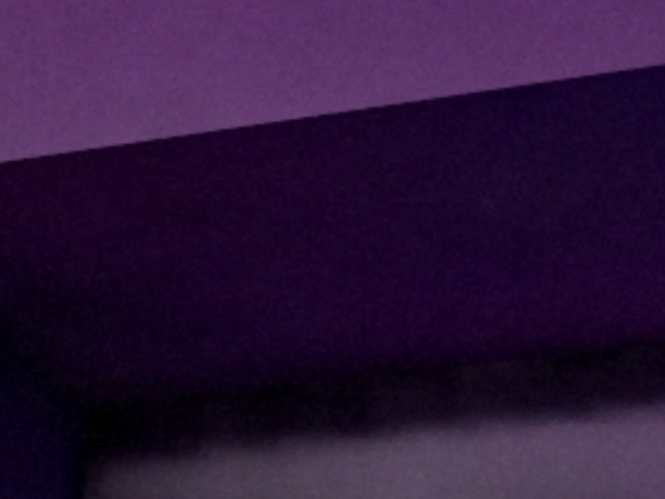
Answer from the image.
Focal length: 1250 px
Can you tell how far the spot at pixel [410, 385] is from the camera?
Approximately 13.3 cm
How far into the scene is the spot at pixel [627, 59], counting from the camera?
Approximately 8.1 cm
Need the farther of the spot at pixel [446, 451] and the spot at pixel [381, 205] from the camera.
The spot at pixel [446, 451]
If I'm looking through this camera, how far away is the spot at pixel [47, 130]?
Approximately 9.2 cm
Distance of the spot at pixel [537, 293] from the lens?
Approximately 11.4 cm
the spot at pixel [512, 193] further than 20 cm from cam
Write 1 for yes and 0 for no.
0
